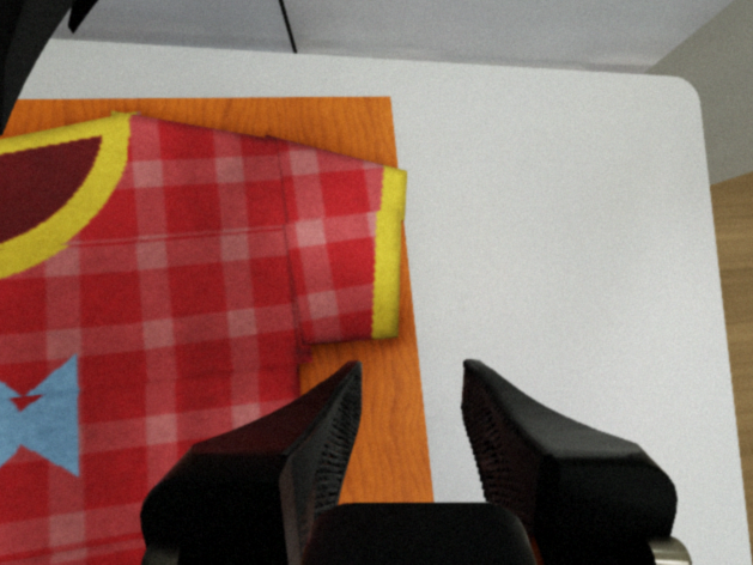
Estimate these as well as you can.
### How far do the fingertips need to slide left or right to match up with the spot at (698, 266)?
11.8 inches right, approximately.

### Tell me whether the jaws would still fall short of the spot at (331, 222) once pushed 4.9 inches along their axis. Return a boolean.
False

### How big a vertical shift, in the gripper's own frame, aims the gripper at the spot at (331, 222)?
That's 2.3 inches up, gripper frame.

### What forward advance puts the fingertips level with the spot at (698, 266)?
7.9 inches ahead.

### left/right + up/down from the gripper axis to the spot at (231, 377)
The gripper should go 3.7 inches left and 0.7 inches down.

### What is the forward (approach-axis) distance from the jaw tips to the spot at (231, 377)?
Approximately 1.2 inches.

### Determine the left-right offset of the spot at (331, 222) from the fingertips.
1.8 inches left, approximately.

